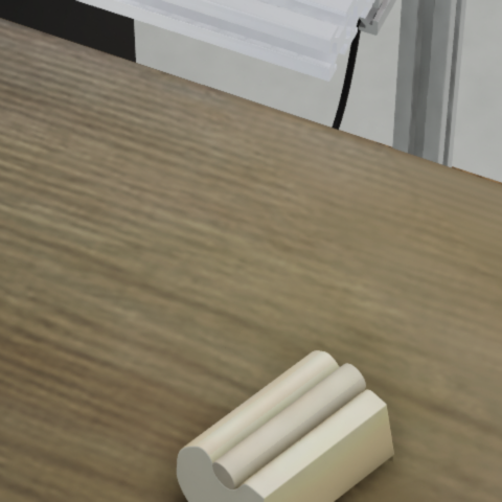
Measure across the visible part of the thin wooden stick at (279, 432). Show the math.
Physical size ≈ 4.8 cm
Edges: (218, 479), (359, 372)
Size in the image = √((359 - 218)² + (479 - 372)²) = 177 px
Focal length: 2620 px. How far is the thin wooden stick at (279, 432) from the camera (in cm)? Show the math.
Depth = focal length × physical size / size in the image = 2620 × 4.8 / 177 = 71.1 cm
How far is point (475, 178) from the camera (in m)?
0.785
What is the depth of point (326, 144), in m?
0.792
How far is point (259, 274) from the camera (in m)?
0.759
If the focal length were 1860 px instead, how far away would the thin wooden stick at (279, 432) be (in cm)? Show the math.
Depth = focal length × physical size / size in the image = 1860 × 4.8 / 177 = 50.4 cm
